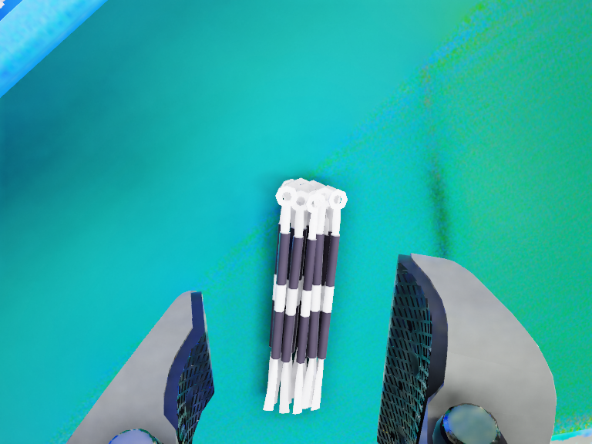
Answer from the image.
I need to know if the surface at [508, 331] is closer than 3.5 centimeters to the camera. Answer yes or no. No.
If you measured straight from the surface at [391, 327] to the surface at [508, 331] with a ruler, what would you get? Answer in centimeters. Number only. 2.8
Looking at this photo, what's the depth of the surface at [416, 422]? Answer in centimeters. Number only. 9.8
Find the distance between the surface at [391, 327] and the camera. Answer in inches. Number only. 4.3
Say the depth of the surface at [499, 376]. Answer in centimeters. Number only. 8.3
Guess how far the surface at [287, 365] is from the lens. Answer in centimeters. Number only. 23.5
